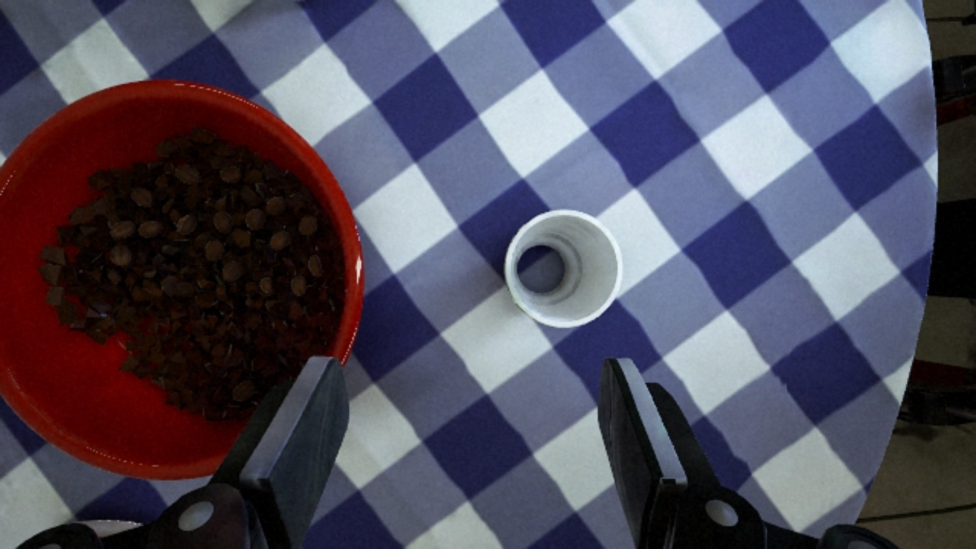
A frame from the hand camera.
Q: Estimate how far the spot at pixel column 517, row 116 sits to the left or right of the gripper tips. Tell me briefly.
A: Approximately 20 millimeters to the right.
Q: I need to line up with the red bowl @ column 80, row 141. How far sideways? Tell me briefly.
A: From here, 169 millimeters to the left.
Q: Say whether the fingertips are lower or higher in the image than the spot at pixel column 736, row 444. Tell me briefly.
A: The fingertips are higher in the image.
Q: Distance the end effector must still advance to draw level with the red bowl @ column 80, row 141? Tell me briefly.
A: 95 millimeters ahead.
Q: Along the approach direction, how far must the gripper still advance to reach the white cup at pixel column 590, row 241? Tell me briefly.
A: Estimated 77 millimeters.
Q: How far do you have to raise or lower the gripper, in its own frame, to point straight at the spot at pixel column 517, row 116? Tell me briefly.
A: It's 49 millimeters up.
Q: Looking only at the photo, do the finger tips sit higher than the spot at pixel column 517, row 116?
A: No.
